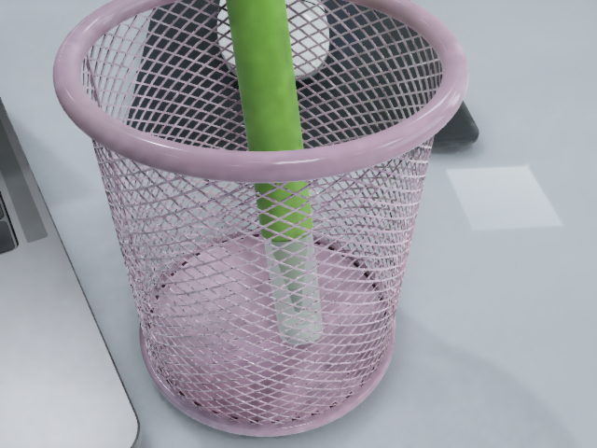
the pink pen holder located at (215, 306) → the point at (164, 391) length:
1.3 inches
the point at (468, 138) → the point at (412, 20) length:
5.3 inches
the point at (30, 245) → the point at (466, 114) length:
7.7 inches
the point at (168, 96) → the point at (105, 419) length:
6.9 inches
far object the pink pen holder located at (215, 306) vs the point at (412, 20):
The pink pen holder located at (215, 306)
